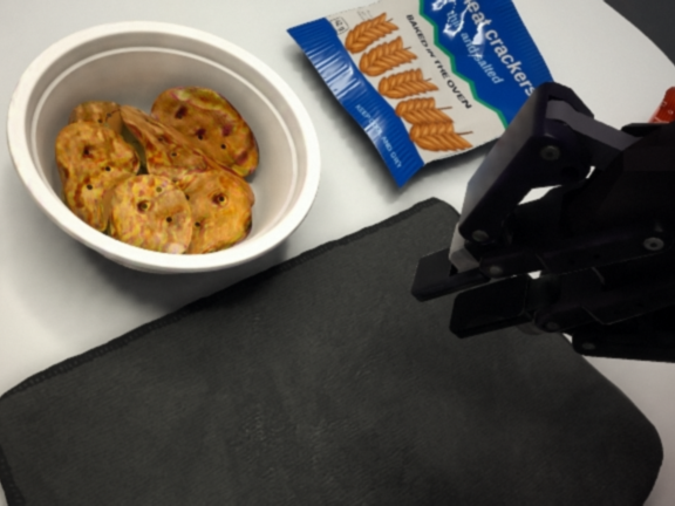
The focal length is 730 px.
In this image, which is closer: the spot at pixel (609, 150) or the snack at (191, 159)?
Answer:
spot at pixel (609, 150)
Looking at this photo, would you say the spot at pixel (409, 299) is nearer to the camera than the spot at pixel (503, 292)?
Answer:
no
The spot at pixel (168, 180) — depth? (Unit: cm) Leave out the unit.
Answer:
36.8
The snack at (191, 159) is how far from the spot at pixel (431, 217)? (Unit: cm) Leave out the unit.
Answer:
16.3
